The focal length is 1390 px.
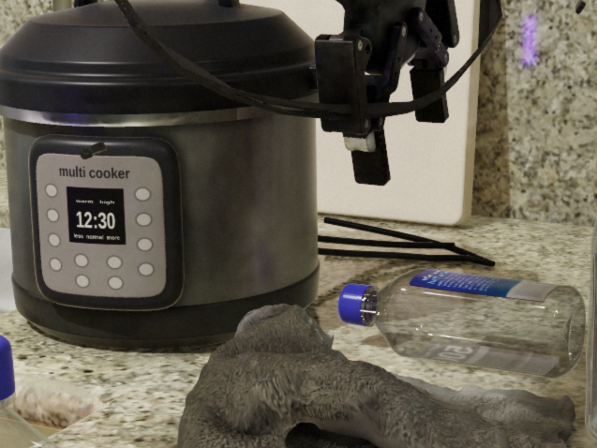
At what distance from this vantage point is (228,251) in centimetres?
104.2

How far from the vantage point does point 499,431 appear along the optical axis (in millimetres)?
712

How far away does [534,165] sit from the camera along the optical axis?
1.436 m

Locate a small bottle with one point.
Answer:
(452, 319)

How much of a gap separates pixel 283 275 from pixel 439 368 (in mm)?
151

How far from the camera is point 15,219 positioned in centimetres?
109.1

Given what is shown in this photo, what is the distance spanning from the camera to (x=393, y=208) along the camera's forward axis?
1.446m

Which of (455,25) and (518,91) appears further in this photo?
(518,91)

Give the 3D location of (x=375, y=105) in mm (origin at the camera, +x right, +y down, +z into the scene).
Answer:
(45, -70, 822)

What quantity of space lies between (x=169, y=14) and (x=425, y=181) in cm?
46.0

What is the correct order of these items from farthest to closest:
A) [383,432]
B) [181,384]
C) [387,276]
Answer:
[387,276] > [181,384] > [383,432]

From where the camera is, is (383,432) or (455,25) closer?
(383,432)

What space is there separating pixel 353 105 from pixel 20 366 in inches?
14.35

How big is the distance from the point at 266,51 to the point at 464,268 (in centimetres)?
34.0

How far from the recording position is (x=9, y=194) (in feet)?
3.609

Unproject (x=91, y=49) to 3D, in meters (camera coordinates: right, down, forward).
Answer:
(-0.151, -0.127, 1.008)

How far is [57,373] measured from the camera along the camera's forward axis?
3.309ft

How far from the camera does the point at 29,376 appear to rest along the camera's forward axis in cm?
100.5
